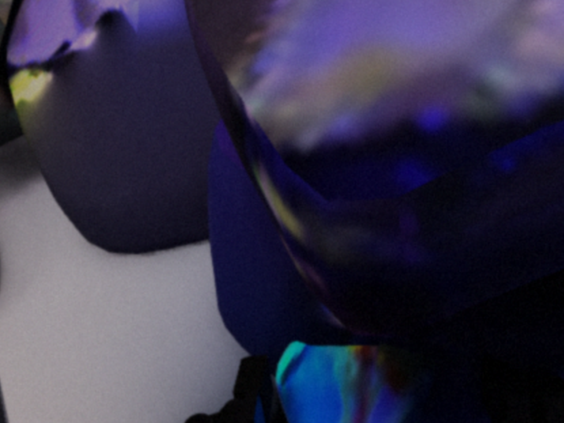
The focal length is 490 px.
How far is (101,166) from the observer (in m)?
0.27

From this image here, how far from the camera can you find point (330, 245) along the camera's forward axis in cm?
7.8

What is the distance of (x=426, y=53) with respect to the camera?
79mm

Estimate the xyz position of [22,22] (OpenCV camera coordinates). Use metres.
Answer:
(-0.130, -0.096, 0.290)

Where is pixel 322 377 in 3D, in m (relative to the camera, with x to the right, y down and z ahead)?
(0.018, 0.064, 0.183)

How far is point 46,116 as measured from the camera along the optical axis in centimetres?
28.0

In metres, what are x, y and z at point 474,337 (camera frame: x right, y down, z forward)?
(0.063, 0.041, 0.147)

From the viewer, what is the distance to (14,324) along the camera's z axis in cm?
28.1

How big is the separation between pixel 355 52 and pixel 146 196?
194 mm

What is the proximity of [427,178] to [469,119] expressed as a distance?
1.1cm

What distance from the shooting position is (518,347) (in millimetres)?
142

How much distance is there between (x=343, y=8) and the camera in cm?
10.1

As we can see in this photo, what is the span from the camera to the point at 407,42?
8.3cm

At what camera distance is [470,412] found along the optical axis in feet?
0.51
